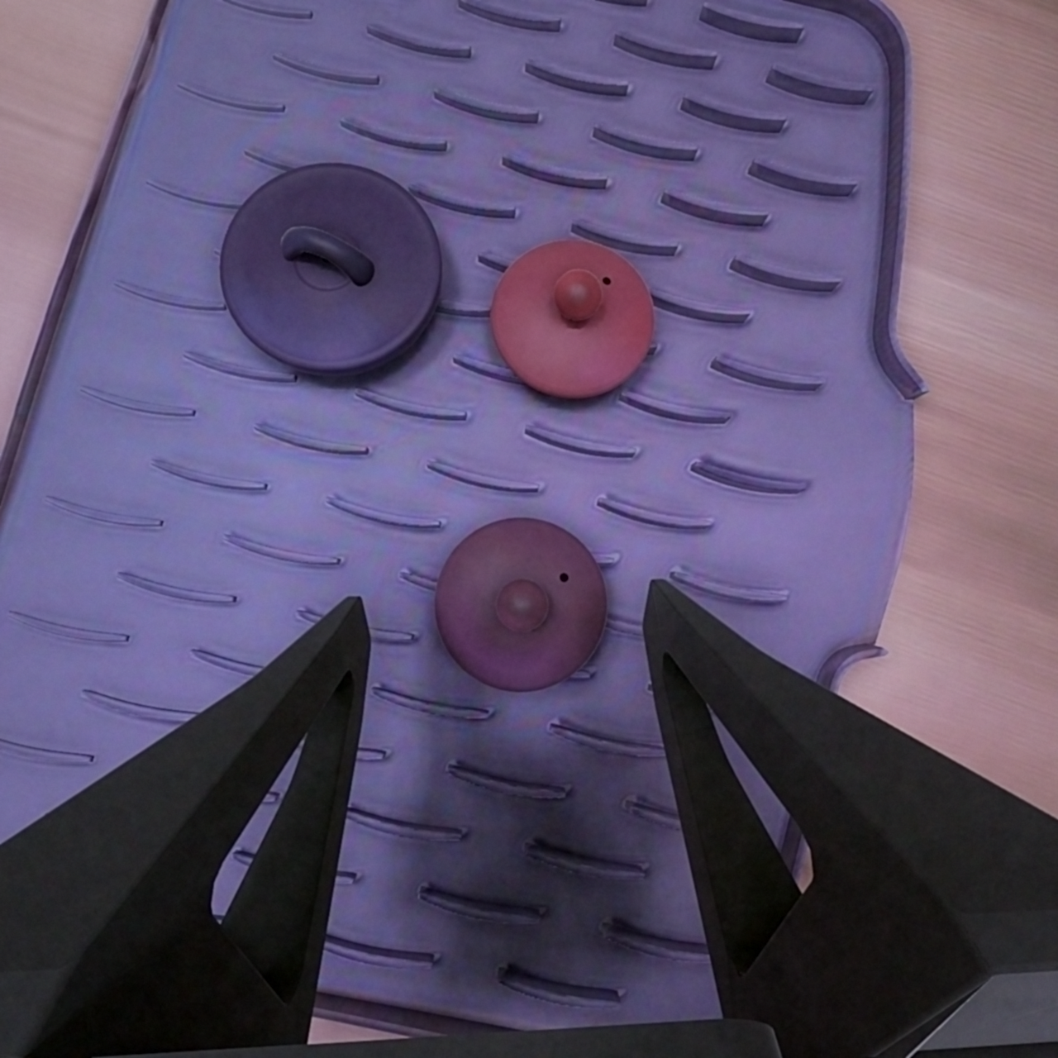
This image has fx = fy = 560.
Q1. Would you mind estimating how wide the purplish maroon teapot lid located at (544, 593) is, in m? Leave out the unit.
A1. 0.045

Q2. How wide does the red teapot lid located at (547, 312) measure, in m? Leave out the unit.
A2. 0.045

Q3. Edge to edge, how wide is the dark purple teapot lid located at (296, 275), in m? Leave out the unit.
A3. 0.059

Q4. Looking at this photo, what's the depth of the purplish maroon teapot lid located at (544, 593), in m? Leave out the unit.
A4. 0.133

